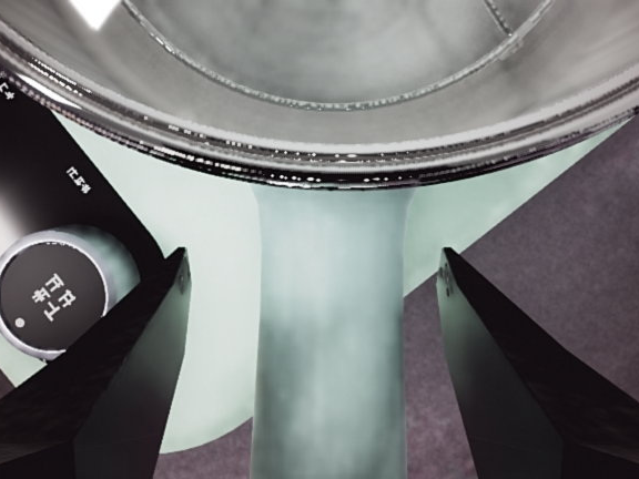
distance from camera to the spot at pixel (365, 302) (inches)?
4.8
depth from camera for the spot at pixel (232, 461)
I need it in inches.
9.8
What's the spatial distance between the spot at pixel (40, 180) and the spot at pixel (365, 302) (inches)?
4.2
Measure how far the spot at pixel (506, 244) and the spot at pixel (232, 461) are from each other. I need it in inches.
4.9
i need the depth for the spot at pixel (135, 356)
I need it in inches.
4.3
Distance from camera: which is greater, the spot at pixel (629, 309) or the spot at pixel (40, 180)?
spot at pixel (629, 309)
